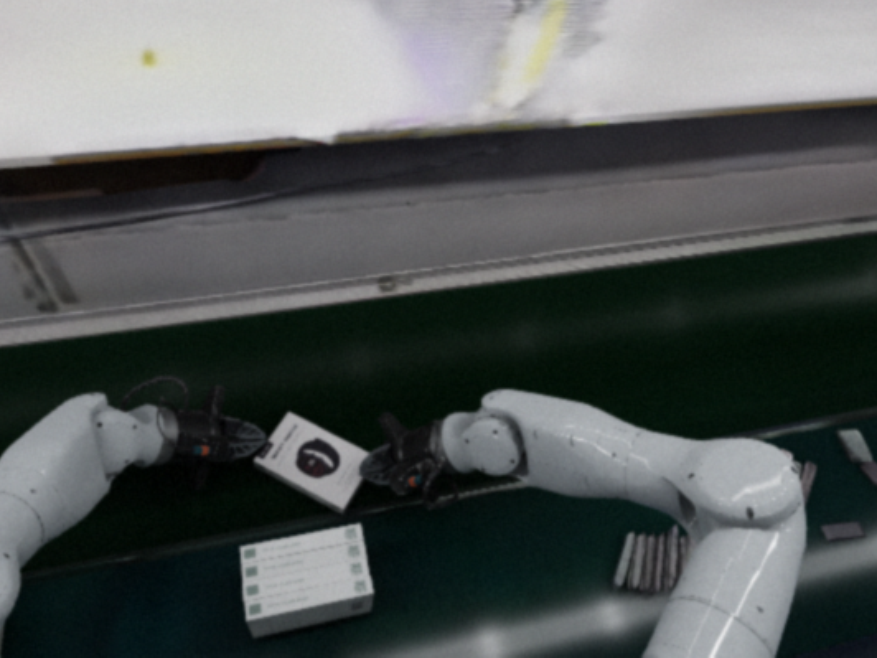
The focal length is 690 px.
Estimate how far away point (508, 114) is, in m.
0.922
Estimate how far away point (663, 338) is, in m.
1.325
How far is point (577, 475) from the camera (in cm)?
79.7
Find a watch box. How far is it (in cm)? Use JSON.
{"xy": [259, 612], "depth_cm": 86.5}
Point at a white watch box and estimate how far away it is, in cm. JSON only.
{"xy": [333, 470], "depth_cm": 107.0}
